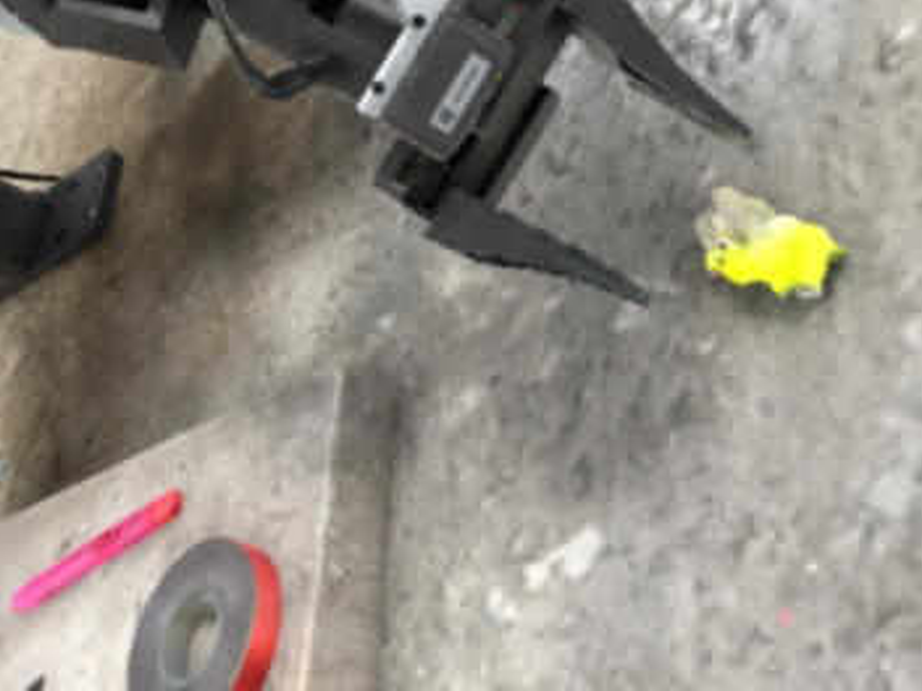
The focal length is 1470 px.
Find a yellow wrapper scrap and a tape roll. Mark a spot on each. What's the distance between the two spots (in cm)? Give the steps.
Yellow wrapper scrap: pixel (742, 258), depth ≈ 55.0 cm
Tape roll: pixel (214, 581), depth ≈ 63.3 cm
Gap in the image plane ≈ 25.8 cm
Depth gap = 63.3 - 55.0 = 8.3 cm
Straight-line distance = sqrt(gap in the image plane^2 + depth gap^2) = sqrt(25.8^2 + 8.3^2) = 27.1 cm
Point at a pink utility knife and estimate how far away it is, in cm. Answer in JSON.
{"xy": [151, 516], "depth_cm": 70.6}
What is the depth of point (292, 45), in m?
0.545
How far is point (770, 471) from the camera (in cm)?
52.3
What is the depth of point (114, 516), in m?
0.742
